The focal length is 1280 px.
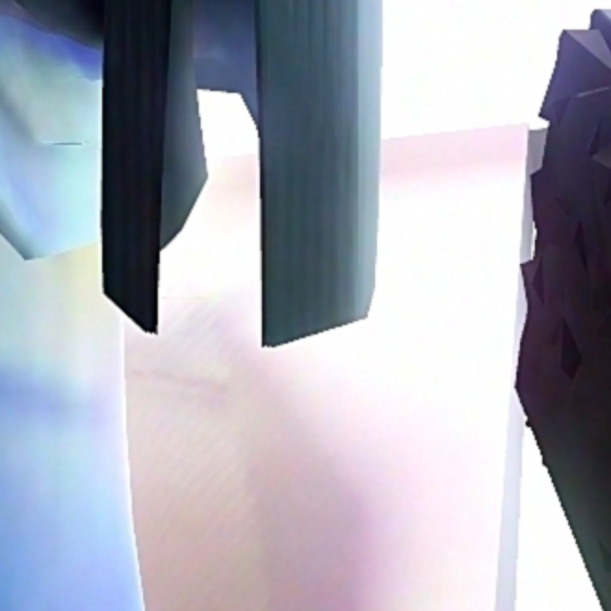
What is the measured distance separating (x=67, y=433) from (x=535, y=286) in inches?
10.36

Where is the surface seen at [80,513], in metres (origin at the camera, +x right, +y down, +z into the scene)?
(-0.059, 0.054, 0.331)

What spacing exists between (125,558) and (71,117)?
16.8cm

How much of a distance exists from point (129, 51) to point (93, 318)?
0.893 ft

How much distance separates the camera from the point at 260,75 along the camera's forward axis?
0.224 feet

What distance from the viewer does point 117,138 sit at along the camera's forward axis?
7.4cm

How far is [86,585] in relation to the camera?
1.085 feet

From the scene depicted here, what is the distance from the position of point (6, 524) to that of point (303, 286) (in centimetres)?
25.1

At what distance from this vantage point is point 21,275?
0.314 meters

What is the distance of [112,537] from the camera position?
0.347 meters

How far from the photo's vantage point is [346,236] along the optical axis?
0.075 meters

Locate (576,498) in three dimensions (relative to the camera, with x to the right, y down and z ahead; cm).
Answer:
(1.5, 1.0, 7.0)

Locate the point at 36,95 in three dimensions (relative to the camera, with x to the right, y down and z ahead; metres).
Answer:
(-0.045, -0.035, 0.212)

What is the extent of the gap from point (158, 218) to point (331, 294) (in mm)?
11

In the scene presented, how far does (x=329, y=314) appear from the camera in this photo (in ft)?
0.252

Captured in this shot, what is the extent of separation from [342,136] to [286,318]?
1.1 centimetres

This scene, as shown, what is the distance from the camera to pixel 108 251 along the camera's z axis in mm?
79

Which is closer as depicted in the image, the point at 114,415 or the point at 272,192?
the point at 272,192

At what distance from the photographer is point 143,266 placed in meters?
0.075
